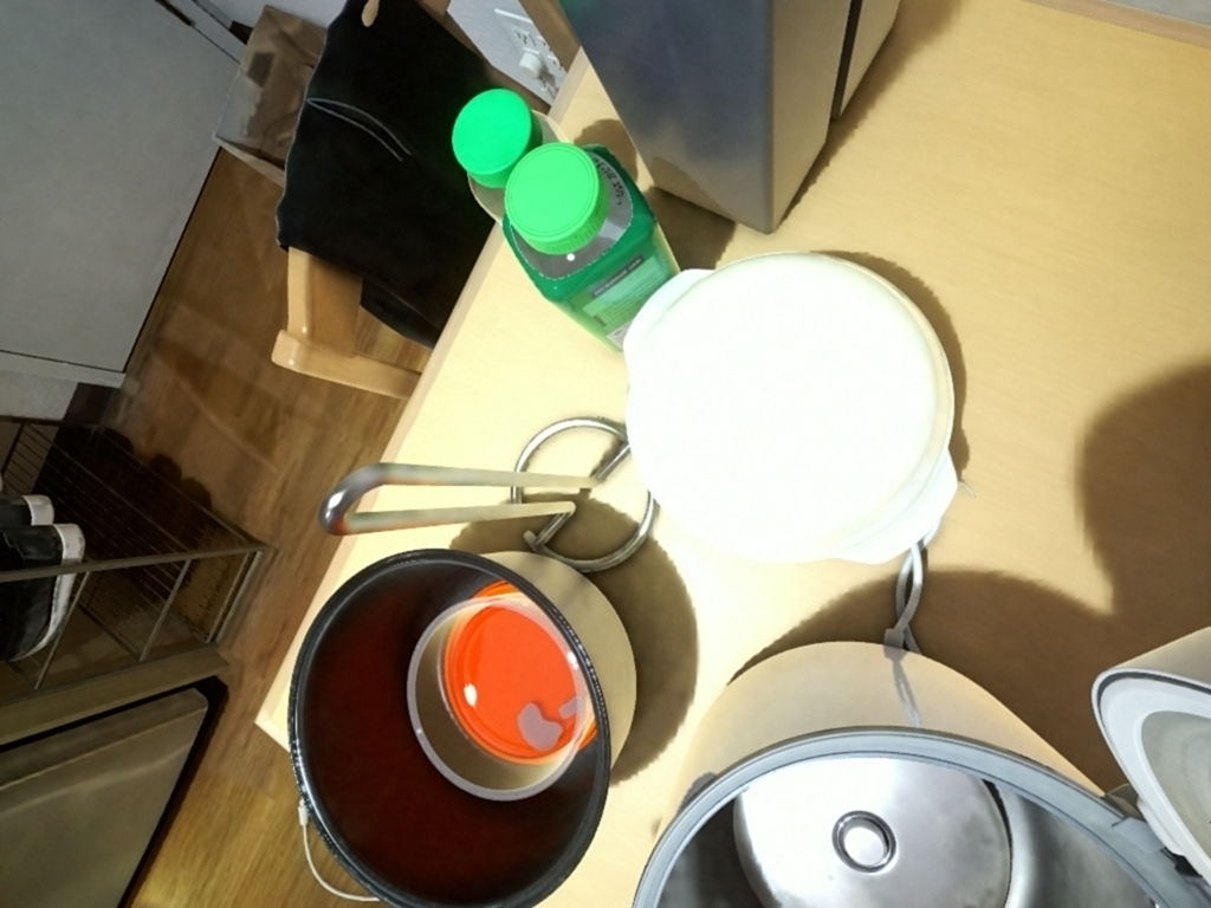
Which is at a greater distance from the camera, the round white kitchenware or the wooden chair near (312,347)?
=> the wooden chair
What's the minimum gripper opening that fits around the round white kitchenware?
=> approx. 196 millimetres
Distance of the metal stand near (342,524) from the lens?
=> approx. 236 millimetres
